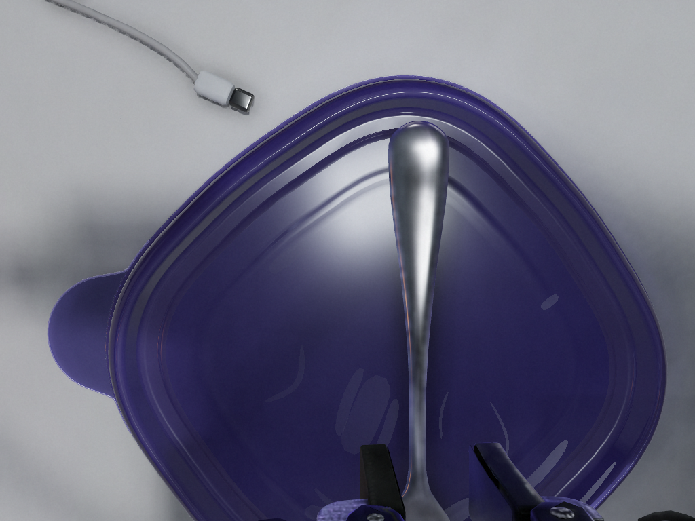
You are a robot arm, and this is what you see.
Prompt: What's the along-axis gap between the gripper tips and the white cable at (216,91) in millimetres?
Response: 41 millimeters

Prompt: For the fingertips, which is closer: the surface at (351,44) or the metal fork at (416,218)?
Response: The metal fork at (416,218)

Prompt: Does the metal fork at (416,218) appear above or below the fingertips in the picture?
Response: Above

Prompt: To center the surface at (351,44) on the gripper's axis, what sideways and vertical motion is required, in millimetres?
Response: 19 millimeters to the left, then 130 millimeters up

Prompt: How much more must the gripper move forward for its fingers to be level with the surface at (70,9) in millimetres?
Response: 48 millimeters

